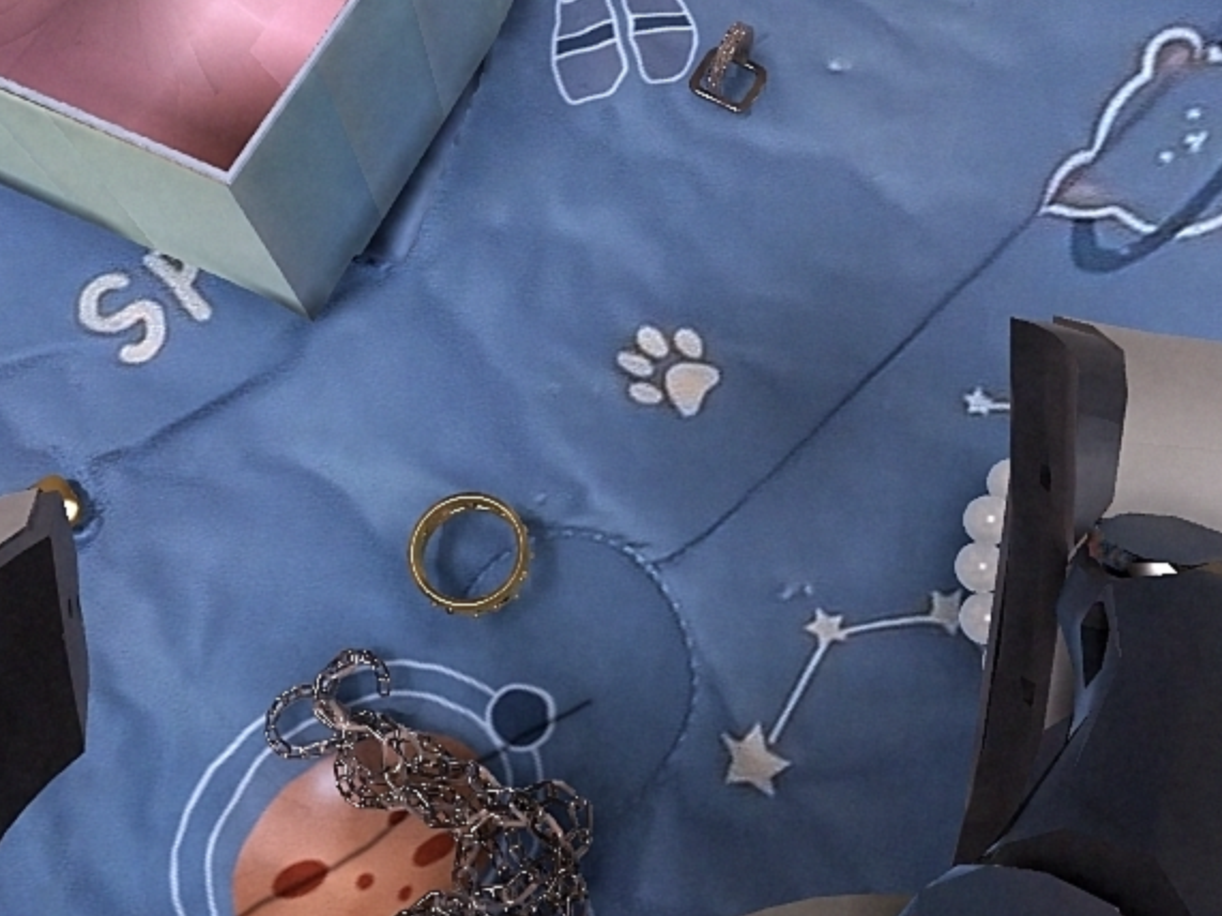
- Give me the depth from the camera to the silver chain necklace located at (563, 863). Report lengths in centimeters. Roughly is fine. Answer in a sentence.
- It's about 20 centimeters away.
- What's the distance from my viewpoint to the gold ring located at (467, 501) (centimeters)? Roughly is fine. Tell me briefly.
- 22 centimeters or so.
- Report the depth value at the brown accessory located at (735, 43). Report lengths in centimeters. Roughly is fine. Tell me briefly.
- Roughly 25 centimeters.
